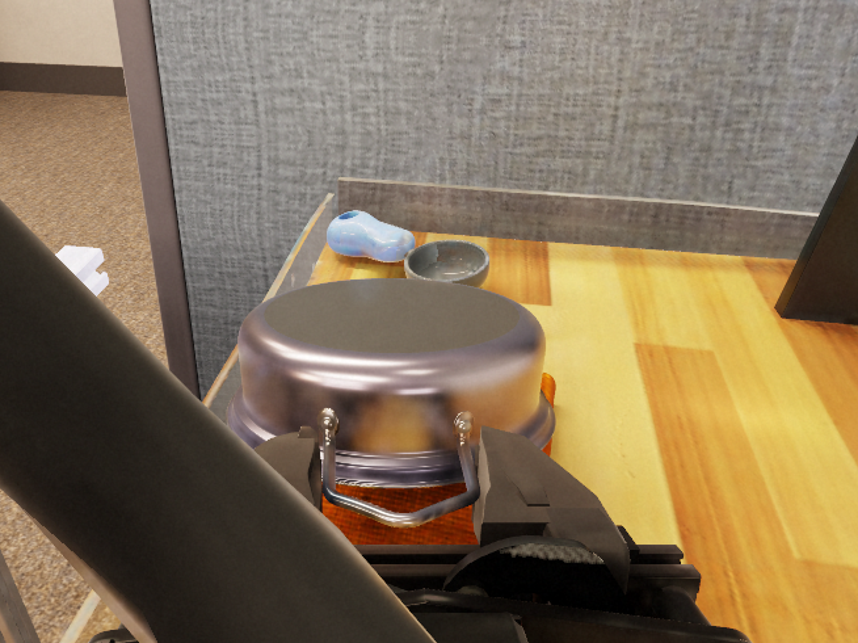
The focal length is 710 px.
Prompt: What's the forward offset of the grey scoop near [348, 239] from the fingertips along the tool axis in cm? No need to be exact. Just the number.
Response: 18

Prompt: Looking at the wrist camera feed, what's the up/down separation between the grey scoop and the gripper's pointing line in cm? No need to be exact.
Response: 3 up

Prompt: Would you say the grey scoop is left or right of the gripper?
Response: left

